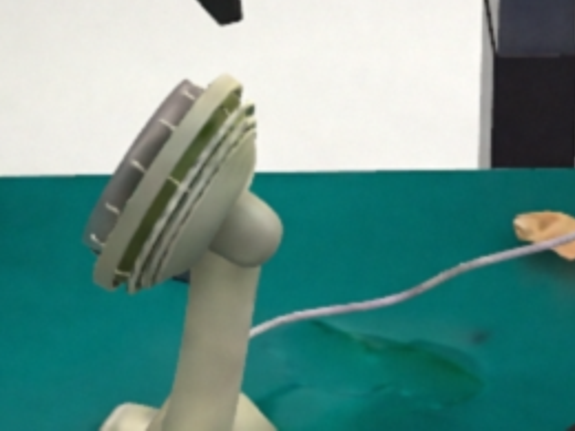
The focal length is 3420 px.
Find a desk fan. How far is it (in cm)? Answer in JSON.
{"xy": [164, 219], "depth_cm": 128.7}
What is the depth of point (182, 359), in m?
1.349
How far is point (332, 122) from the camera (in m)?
3.056
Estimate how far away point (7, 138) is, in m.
3.034
